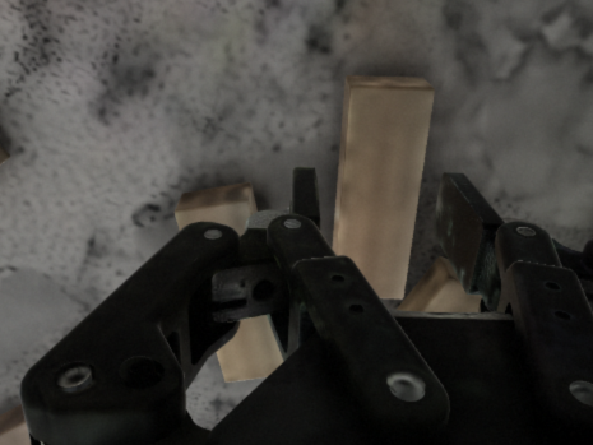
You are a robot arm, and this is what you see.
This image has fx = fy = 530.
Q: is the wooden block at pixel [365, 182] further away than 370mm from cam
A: nope
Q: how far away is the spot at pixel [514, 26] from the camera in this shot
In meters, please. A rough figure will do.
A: ~0.16m
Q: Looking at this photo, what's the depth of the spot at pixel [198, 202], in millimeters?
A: ~175mm
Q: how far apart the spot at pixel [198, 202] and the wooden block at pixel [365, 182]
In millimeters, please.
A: ~55mm
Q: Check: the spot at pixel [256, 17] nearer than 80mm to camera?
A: nope
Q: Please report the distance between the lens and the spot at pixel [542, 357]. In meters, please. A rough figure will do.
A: ~0.08m
